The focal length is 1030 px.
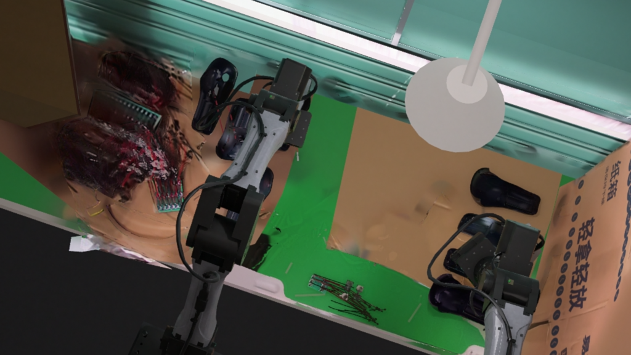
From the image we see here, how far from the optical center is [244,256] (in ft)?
5.21

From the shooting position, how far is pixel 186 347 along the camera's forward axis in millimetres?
1710

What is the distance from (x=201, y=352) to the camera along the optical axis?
5.634 ft

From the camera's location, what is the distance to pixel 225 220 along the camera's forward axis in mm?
1575

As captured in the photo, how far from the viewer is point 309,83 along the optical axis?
6.186ft

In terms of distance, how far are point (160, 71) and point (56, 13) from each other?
0.27 meters

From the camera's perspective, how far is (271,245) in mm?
1942

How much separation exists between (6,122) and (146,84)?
0.902 feet

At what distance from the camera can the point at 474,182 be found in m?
1.99

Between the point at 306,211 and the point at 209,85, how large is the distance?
1.022 feet

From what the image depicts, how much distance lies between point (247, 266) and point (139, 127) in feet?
1.10

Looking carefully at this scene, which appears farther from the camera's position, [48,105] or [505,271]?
[48,105]

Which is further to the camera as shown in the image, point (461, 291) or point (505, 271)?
point (461, 291)

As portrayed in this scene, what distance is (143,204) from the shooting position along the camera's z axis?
76.48 inches

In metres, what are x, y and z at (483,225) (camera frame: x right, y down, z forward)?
(0.322, 0.091, 1.977)

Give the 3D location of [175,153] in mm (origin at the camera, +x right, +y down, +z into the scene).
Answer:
(-266, -45, 1967)

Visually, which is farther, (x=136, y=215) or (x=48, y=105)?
(x=136, y=215)

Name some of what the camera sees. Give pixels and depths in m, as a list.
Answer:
- wired terminal sets (319, 286): 1.918 m
- wired electronic components (166, 201): 1.941 m
- empty housing (501, 193): 1.990 m
- green work mat (309, 191): 1.981 m
